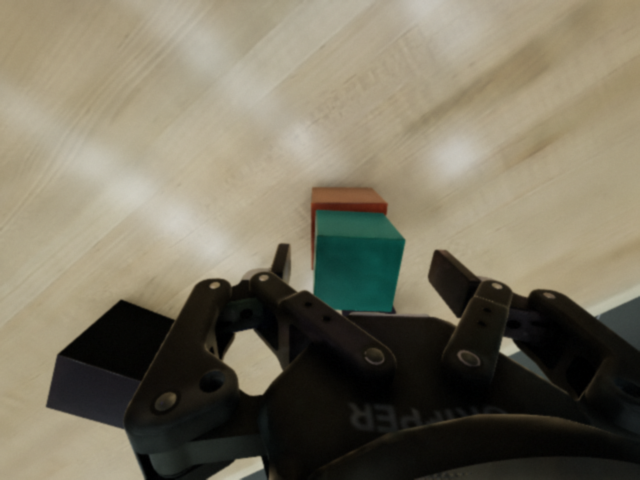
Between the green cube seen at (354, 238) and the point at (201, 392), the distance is 8.8 cm.
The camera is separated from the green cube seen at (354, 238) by 12.7 cm.
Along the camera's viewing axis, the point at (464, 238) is 23.2 cm out.
